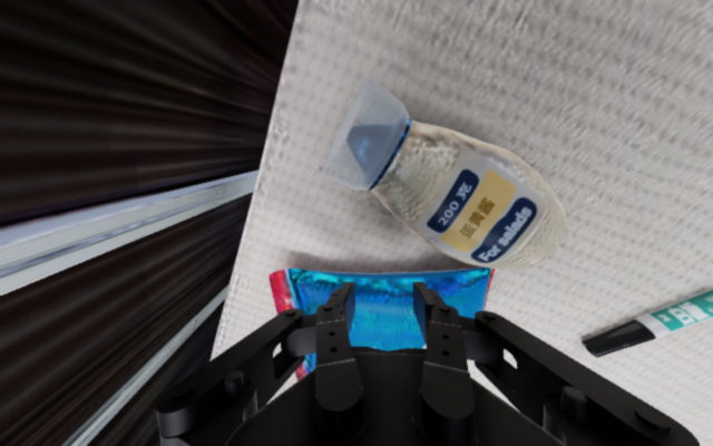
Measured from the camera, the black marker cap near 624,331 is one hundred eighty-two millimetres away.
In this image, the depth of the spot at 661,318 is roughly one hundred seventy-four millimetres.
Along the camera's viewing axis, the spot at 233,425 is sixty millimetres out.
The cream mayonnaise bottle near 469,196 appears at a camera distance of one hundred seventeen millimetres.
